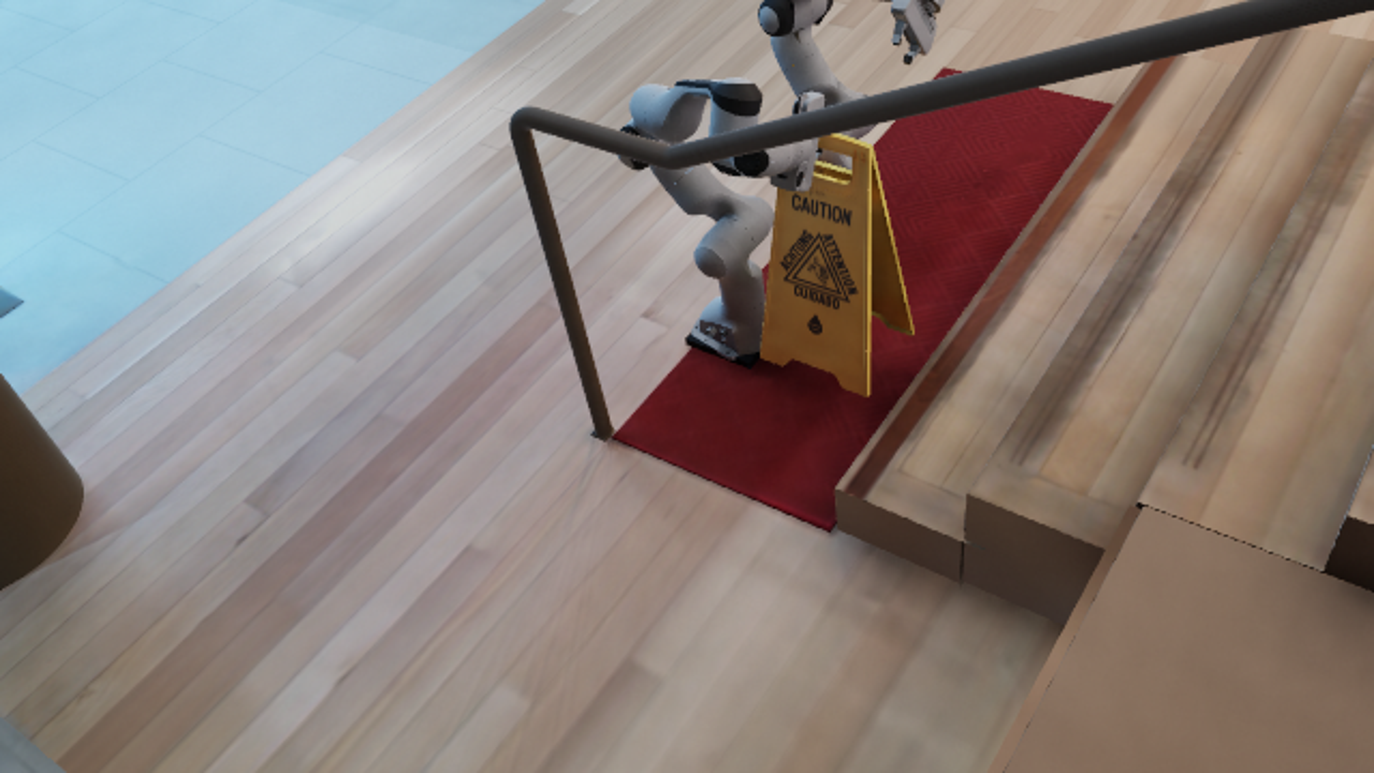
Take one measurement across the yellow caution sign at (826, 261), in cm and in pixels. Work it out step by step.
Physical span: about 30.3 cm
Opposite edges: (771, 256), (901, 270)
Span in pixels = sqrt((901 - 771)^2 + (270 - 256)^2) = 131 px
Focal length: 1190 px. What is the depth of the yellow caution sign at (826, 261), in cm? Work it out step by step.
Distance from the camera = focal length * physical span / span in pixels = 1190 * 30.3 / 131 = 275.2 cm
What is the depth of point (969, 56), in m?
3.937
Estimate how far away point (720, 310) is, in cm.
302.7
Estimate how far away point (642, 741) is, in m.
2.364
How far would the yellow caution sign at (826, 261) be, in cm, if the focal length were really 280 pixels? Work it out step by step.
Distance from the camera = focal length * physical span / span in pixels = 280 * 30.3 / 131 = 64.8 cm
